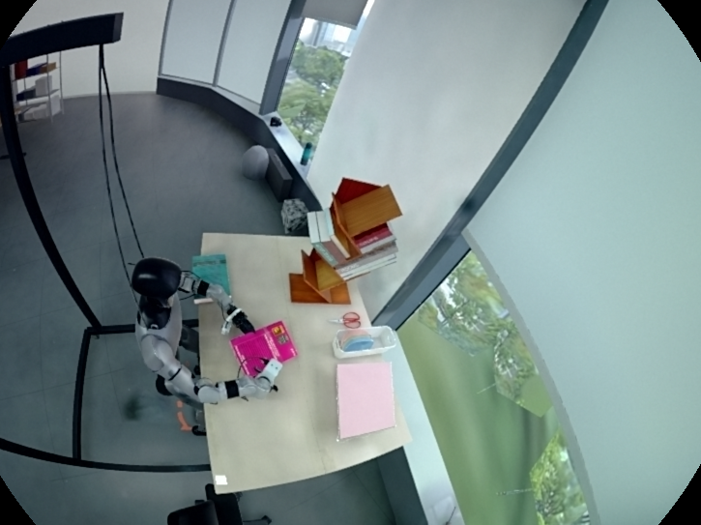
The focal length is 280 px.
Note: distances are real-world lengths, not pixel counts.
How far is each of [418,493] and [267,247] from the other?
1.605 meters

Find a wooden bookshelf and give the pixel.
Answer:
(348,202)

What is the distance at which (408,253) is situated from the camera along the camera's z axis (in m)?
1.436

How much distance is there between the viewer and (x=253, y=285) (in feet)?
4.126

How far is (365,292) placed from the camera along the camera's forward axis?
1835 millimetres

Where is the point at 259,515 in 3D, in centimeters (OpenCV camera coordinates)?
(-51.0, 143.9, 107.0)

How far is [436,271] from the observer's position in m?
1.419

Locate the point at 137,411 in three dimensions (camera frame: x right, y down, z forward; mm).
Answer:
(-1286, 904, 1183)

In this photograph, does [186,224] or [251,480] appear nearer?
[251,480]

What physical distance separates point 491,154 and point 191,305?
6.747 feet

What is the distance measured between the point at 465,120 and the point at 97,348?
8.274ft

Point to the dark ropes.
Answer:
(115,161)

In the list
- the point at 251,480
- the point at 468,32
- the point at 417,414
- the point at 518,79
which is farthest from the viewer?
the point at 417,414

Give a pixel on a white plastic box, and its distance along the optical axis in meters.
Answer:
(385, 331), 1.281 meters

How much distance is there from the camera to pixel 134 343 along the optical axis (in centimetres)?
144.0

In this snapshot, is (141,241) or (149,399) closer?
(149,399)

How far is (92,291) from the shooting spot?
58.52 inches

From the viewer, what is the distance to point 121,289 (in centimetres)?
162.0

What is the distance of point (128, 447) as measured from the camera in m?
1.011

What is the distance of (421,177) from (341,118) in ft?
3.725
